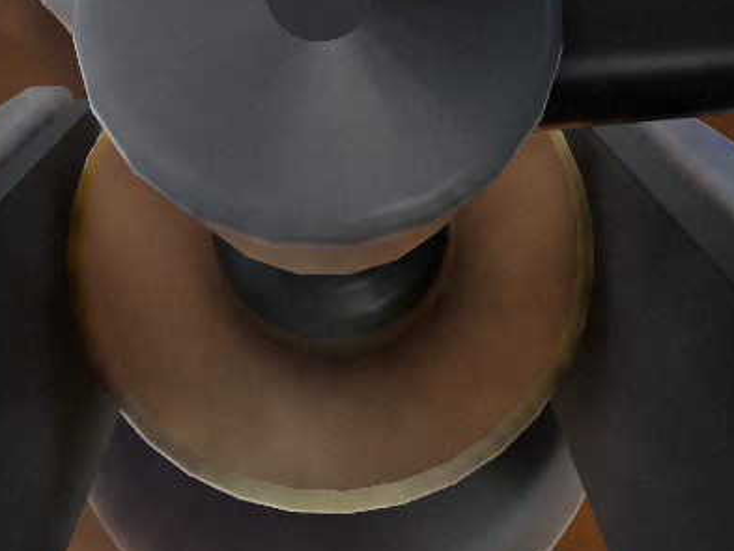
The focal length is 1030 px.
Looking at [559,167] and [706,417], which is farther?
[559,167]

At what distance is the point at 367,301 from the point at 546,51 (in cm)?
3.2

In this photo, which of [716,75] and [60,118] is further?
[60,118]

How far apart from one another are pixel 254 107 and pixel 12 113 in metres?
0.048

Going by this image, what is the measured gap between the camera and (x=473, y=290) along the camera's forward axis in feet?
0.239

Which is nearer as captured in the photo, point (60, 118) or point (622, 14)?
point (622, 14)

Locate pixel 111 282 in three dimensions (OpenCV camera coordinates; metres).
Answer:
(-0.018, 0.001, 0.072)

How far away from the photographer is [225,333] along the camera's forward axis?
0.235 ft

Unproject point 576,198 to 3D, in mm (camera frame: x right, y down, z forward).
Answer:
(15, -6, 74)

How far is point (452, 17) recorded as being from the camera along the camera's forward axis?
0.124 feet

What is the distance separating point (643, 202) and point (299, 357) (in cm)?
2.5

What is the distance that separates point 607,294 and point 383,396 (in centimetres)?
1.7

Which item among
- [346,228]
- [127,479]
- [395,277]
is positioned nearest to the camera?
[346,228]

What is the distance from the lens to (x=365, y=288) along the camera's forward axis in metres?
0.067

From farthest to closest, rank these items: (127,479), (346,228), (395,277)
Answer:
(127,479)
(395,277)
(346,228)

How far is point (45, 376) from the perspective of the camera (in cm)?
7.1

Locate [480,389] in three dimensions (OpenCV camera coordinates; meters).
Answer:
(0.008, 0.008, 0.071)

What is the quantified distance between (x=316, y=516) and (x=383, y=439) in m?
0.036

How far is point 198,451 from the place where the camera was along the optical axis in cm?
7.0

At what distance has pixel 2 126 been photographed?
2.95 inches

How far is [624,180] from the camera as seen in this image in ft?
0.217

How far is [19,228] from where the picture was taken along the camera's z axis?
0.216ft
